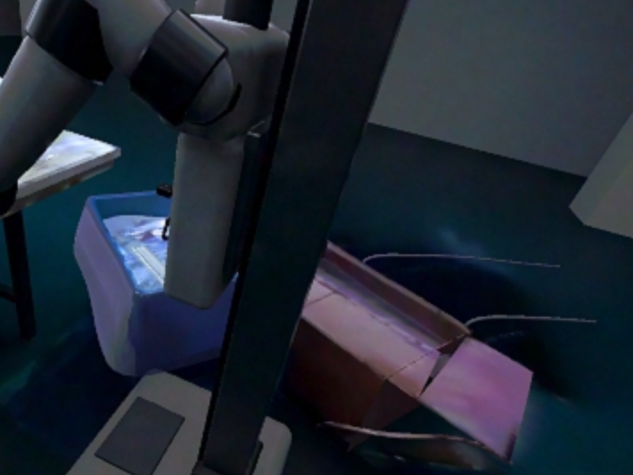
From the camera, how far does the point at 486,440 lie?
45.39 inches

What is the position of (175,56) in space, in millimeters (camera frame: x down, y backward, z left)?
(-169, -379, 134)

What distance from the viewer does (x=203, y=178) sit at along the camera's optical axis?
0.547 m

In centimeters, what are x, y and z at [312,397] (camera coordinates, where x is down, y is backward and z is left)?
(54.6, -141.2, 2.7)

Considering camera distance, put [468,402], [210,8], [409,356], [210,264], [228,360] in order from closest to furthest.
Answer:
1. [210,264]
2. [210,8]
3. [228,360]
4. [468,402]
5. [409,356]

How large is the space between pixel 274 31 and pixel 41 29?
0.310 m

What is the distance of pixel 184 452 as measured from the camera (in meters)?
0.969

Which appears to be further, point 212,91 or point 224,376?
point 224,376

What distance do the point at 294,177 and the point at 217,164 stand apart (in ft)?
0.334

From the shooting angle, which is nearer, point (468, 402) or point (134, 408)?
point (134, 408)

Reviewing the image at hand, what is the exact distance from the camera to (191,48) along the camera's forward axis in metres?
0.385

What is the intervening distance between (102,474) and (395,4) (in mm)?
1044

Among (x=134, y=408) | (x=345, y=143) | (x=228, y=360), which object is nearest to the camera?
(x=345, y=143)

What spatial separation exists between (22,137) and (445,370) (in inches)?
50.52

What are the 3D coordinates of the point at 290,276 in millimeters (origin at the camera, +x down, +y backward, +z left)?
(59, -626, 44)

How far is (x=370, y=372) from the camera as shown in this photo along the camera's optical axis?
1.248 meters

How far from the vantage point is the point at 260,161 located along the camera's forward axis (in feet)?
1.898

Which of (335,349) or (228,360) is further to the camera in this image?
(335,349)

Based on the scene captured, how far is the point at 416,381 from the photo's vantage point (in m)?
1.262

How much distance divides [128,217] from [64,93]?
4.046 ft

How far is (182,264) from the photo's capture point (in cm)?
61.2

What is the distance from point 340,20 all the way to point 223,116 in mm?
161

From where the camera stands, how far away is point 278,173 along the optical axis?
563mm
